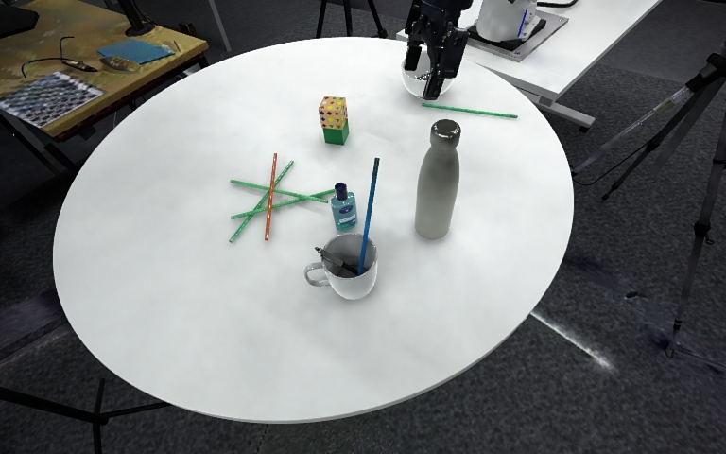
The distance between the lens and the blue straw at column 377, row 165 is 562 millimetres.
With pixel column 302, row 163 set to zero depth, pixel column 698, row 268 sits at 560 millimetres.
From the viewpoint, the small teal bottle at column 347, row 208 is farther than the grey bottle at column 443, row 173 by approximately 120 millimetres.
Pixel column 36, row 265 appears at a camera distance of 1652 millimetres.
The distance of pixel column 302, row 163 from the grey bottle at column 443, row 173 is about 417 millimetres.
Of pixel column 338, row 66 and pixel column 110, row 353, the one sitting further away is pixel column 338, row 66.
